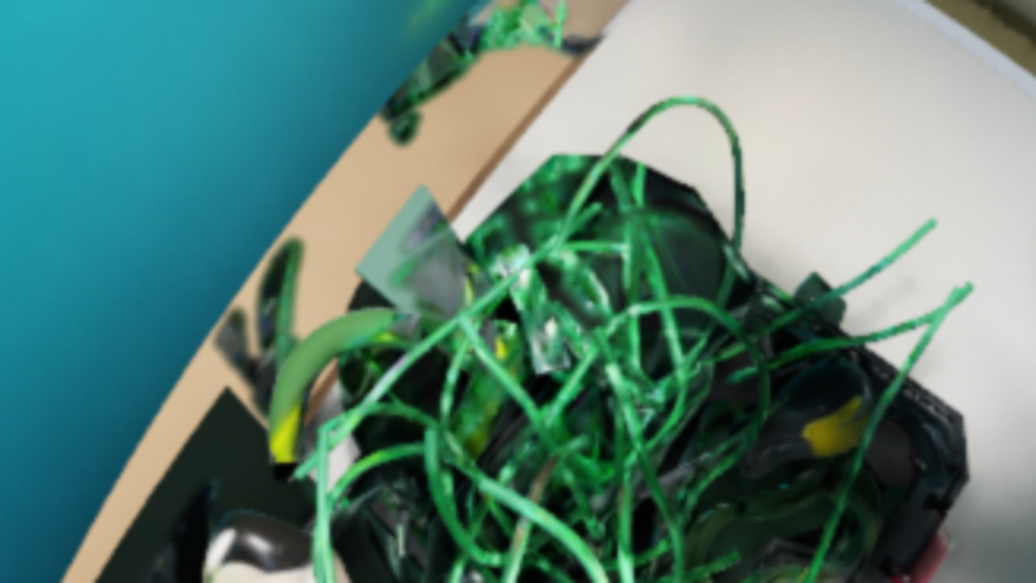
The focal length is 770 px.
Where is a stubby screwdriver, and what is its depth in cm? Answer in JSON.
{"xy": [787, 435], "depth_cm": 27.7}
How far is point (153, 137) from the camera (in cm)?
26.1
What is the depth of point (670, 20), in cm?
37.0
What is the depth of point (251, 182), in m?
0.34
